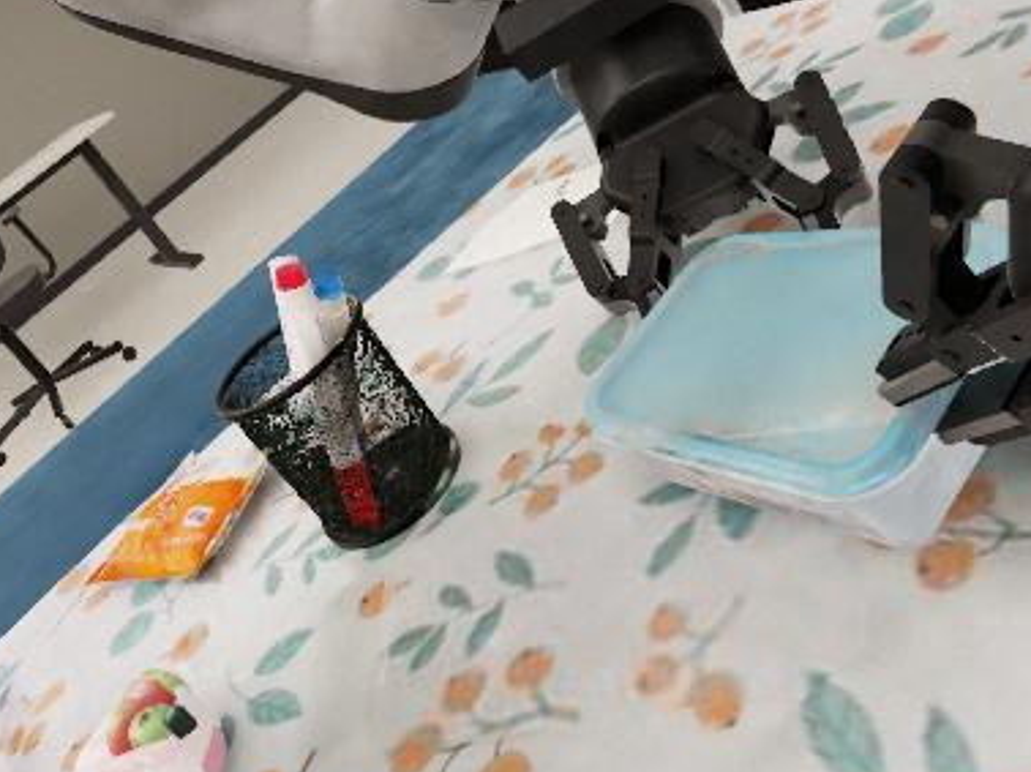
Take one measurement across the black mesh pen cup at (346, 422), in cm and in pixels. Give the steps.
Actual size ~ 12.8 cm
Edge pixels: (265, 332), (426, 512)
Size in the image = sqrt((426 - 265)**2 + (512 - 332)**2) = 241 px
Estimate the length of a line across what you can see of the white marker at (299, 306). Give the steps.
Actual size ~ 4.9 cm
Edge pixels: (285, 264), (318, 362)
Size in the image = sqrt((318 - 285)**2 + (362 - 264)**2) = 103 px
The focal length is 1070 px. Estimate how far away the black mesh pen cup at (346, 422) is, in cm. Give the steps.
Distance = focal length * actual size / size in the image = 1070 * 12.8 / 241 = 56.8 cm
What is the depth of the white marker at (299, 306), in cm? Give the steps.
Distance = focal length * actual size / size in the image = 1070 * 4.9 / 103 = 50.9 cm
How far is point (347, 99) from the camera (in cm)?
62.5
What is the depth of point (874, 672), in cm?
31.3
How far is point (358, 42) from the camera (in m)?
0.598
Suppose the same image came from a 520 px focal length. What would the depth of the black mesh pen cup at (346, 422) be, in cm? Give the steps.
Distance = focal length * actual size / size in the image = 520 * 12.8 / 241 = 27.6 cm
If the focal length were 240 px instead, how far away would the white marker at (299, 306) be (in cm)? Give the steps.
Distance = focal length * actual size / size in the image = 240 * 4.9 / 103 = 11.4 cm
